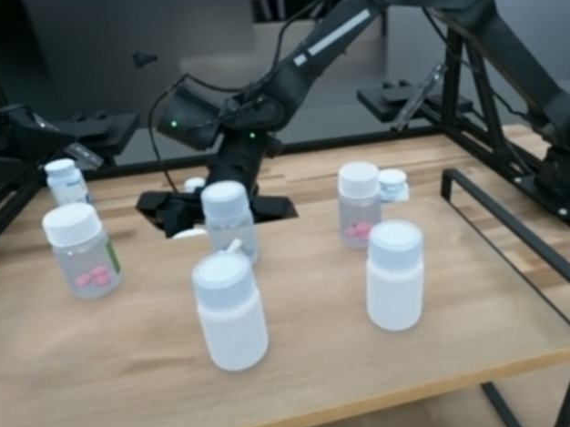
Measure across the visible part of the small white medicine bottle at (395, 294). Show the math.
Real span ≈ 3.3 cm
Edges: (367, 294), (421, 295)
Span in the image = √((421 - 367)² + (295 - 294)²) = 54 px
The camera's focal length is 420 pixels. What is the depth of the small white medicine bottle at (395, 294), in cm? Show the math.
Distance from the camera = focal length × real span / span in the image = 420 × 3.3 / 54 = 25.7 cm
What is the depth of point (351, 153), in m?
0.891
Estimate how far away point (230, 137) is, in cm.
51.2
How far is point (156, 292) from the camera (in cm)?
29.9
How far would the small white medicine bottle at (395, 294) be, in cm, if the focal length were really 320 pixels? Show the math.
Distance from the camera = focal length × real span / span in the image = 320 × 3.3 / 54 = 19.6 cm
